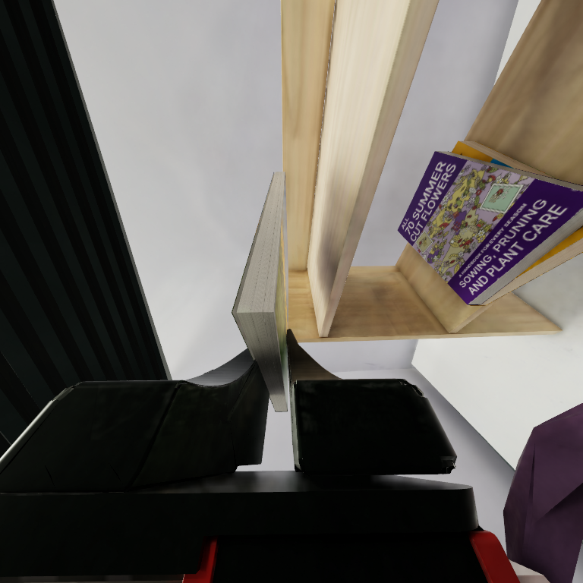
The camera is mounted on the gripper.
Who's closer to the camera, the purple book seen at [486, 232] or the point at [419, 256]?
I'd say the purple book seen at [486, 232].

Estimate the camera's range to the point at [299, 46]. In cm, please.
The point at [299, 46] sits about 18.7 cm away.

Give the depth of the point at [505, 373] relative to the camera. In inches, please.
14.9 in from the camera.

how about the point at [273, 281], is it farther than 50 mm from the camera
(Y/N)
Y

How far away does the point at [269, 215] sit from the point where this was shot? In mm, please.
The camera is 106 mm from the point at [269, 215].

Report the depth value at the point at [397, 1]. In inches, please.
About 3.3 in.

